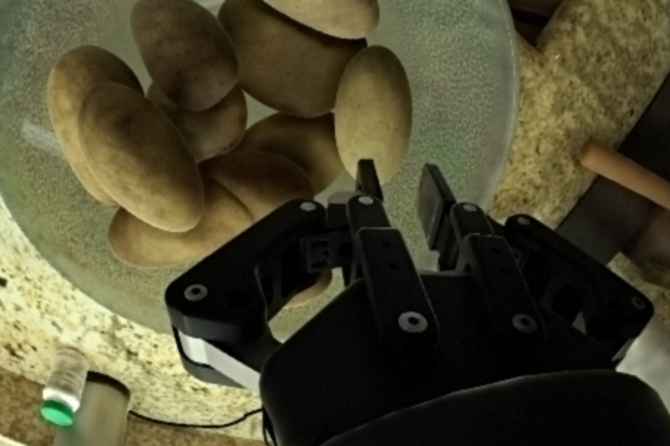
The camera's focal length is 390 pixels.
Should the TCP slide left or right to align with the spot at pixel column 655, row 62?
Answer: right
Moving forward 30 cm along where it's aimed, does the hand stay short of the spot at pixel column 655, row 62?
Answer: No
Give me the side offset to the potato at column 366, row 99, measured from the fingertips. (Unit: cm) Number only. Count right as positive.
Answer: -0.9
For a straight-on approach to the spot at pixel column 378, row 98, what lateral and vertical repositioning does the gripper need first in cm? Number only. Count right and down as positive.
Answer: [-0.3, -2.4]
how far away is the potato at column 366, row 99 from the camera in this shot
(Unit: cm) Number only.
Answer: 20.5
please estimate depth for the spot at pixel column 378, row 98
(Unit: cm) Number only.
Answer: 20.4
